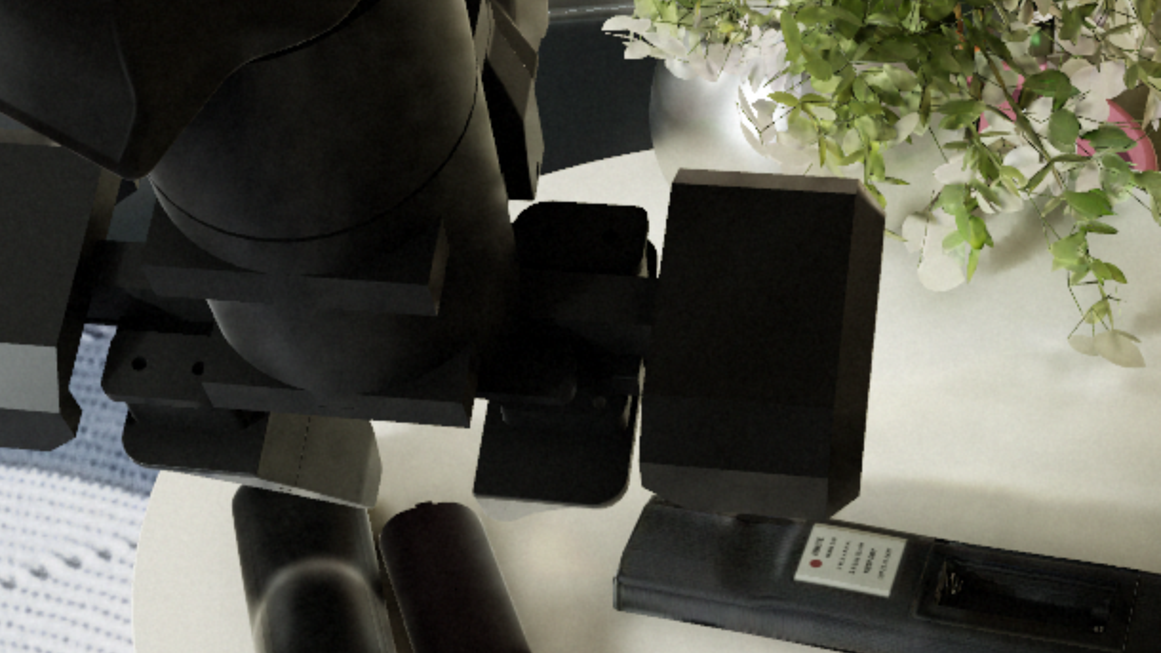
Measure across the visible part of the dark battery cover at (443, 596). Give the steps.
Physical span ≈ 3.3 cm
Opposite edges: (400, 611), (503, 576)
Span in pixels = √((503 - 400)² + (611 - 576)²) = 109 px
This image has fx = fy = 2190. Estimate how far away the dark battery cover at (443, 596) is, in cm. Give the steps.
Depth = focal length · physical span / span in pixels = 2190 · 3.3 / 109 = 66.3 cm
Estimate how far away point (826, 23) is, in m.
0.703
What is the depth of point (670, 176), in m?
0.790
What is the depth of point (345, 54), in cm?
30.4
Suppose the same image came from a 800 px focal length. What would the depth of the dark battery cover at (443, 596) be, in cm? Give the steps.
Depth = focal length · physical span / span in pixels = 800 · 3.3 / 109 = 24.2 cm
